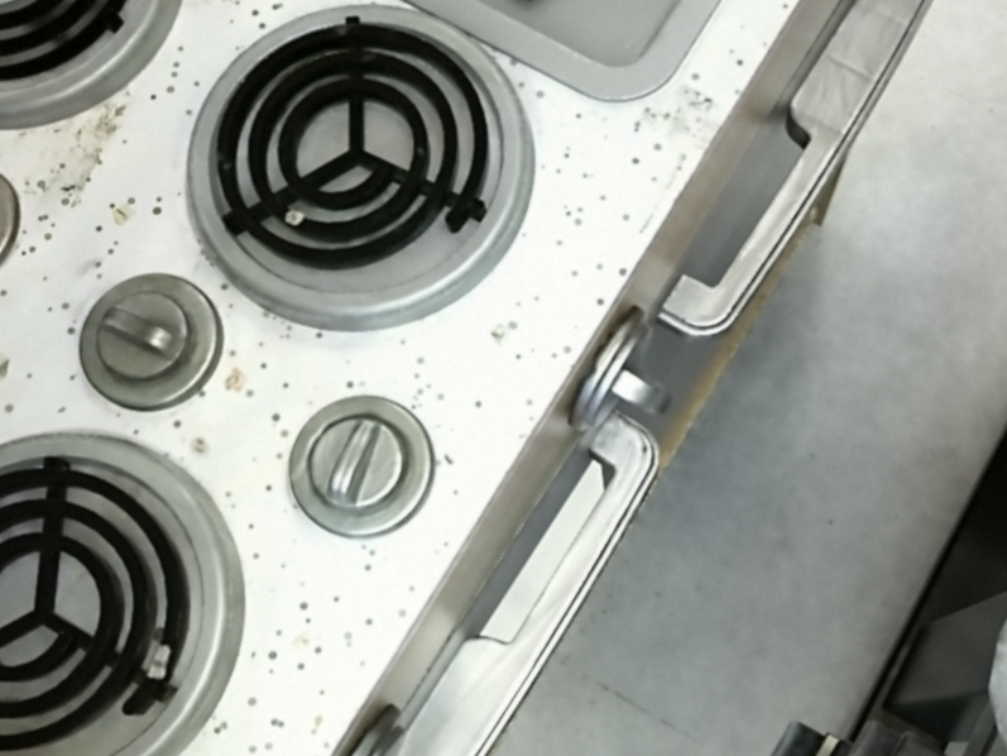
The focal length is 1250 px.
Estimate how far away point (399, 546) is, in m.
0.454
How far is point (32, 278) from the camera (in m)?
0.481
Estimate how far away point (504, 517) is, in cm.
52.0
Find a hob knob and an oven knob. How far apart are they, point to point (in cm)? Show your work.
Hob knob: pixel (346, 473), depth ≈ 43.9 cm
Oven knob: pixel (624, 387), depth ≈ 50.3 cm
Offset in the image plane ≈ 10.3 cm
Depth offset = 50.3 − 43.9 = 6.4 cm
Total distance = √(offset in the image plane² + depth offset²) = √(10.3² + 6.4²) = 12.1 cm
